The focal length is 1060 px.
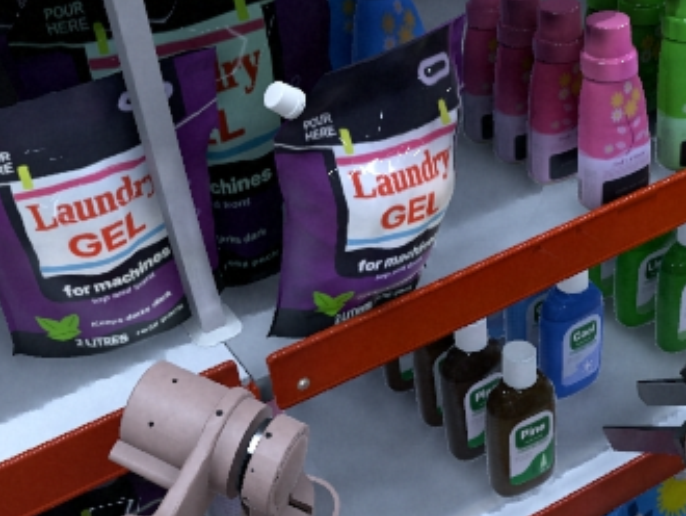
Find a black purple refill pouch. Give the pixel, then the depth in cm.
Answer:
(17, 175), 72.2 cm

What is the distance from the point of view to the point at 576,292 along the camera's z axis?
111.1 cm

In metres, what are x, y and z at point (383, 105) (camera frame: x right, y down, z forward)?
(0.027, -0.104, 0.717)

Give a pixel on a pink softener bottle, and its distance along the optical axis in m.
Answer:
[618, 84], 0.844 m

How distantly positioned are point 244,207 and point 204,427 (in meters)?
0.250

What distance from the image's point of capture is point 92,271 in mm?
758

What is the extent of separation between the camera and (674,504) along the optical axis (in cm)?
120.5

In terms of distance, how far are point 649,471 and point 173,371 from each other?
63.3 centimetres

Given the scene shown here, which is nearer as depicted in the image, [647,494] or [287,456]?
[287,456]

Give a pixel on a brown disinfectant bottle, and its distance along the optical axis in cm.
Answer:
(520, 456), 104.8 cm

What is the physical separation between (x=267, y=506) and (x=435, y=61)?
0.318m

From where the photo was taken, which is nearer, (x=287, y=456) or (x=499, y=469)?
(x=287, y=456)

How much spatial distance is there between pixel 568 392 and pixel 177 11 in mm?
636

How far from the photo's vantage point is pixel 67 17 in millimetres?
757

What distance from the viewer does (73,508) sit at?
2.635ft

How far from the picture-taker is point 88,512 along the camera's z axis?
2.643ft

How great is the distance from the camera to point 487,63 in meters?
0.965

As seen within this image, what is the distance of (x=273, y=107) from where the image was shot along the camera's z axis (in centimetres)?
67.3

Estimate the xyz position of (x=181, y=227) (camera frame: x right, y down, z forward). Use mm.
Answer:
(-117, -22, 758)
